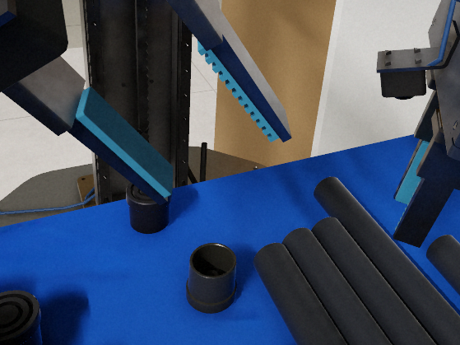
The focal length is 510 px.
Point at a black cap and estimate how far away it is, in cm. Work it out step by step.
Position in the image: (216, 277)
Opposite edges: (211, 243), (211, 313)
Size in pixels = 313 - 243 = 70 px
True size ≈ 4.2 cm
Distance from the camera = focal length * true size / size in pixels = 510 * 4.2 / 70 = 30.6 cm
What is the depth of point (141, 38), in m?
0.679
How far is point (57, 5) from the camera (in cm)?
11.4
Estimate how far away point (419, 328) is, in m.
0.301
